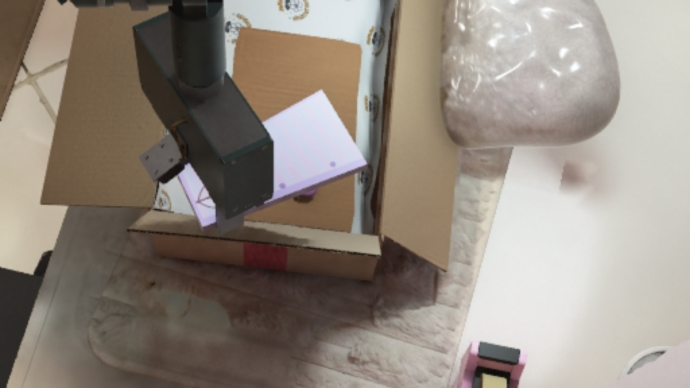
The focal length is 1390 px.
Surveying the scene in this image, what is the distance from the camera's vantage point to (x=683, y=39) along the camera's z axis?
5.414ft

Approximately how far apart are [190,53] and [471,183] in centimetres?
59.9

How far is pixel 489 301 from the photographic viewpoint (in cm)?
150.7

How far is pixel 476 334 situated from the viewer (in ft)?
4.891

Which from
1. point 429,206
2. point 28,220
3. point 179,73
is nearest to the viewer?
point 179,73

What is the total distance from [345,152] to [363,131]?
9.50 inches

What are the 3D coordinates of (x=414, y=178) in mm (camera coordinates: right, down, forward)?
(72, -16, 1442)

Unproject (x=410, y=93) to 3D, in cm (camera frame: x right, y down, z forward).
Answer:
(6.9, -10.5, 146.5)

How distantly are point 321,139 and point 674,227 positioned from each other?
50.2cm

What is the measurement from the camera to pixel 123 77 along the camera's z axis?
144.5 centimetres

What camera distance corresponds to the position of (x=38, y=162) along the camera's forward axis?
7.688ft

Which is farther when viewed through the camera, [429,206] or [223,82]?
[429,206]

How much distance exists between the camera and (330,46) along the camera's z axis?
150.3 centimetres

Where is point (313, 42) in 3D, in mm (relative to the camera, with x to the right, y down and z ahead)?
(-34, -163, 1499)

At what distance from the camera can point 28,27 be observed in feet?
7.993

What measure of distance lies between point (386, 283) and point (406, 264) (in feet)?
0.102

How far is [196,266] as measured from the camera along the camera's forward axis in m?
1.493

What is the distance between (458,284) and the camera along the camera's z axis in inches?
59.23

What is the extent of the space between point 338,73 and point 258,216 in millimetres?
192

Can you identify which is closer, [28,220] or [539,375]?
[539,375]

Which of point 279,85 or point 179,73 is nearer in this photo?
point 179,73

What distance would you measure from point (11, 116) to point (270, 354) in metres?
1.078

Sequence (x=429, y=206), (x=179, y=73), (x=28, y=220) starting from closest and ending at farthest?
(x=179, y=73)
(x=429, y=206)
(x=28, y=220)
